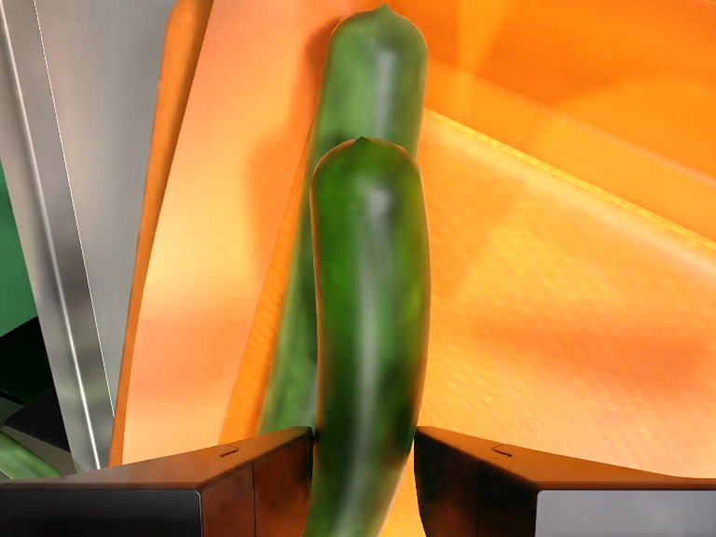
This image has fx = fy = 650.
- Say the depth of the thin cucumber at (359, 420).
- roughly 12.7 centimeters
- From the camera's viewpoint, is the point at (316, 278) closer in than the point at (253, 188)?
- yes
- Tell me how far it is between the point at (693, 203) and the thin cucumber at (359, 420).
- roughly 7.9 centimeters
